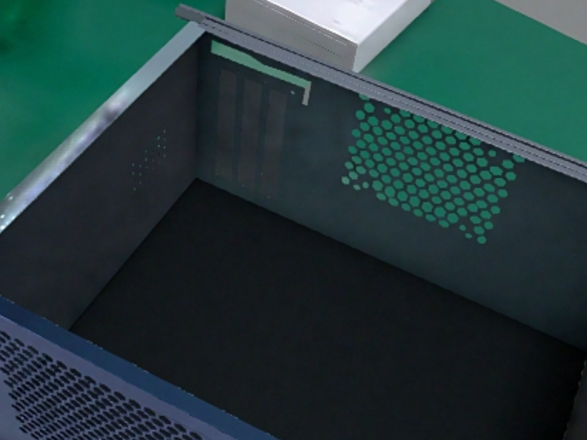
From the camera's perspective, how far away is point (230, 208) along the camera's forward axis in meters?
0.63

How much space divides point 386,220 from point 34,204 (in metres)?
0.25

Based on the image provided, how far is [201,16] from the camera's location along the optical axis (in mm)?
529

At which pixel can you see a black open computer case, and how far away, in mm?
(210, 352), 543 mm

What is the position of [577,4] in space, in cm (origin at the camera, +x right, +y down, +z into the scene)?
(80.8, -61.2, 229.4)

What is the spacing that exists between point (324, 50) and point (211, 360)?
13.46 inches

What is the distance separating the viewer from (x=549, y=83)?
2.618 ft

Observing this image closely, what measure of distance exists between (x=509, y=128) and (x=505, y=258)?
228mm

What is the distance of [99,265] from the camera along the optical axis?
55.0 cm

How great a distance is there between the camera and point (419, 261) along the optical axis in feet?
1.95

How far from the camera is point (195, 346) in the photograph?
54.5 cm

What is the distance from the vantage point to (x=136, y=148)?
1.732 ft

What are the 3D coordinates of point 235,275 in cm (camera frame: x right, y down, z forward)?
(-4.2, 4.1, 58.8)

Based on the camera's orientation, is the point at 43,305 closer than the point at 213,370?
Yes

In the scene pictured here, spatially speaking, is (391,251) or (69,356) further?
(391,251)

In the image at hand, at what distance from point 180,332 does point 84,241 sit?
3.63 inches

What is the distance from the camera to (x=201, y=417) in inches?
13.50

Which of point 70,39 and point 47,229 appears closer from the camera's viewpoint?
point 47,229
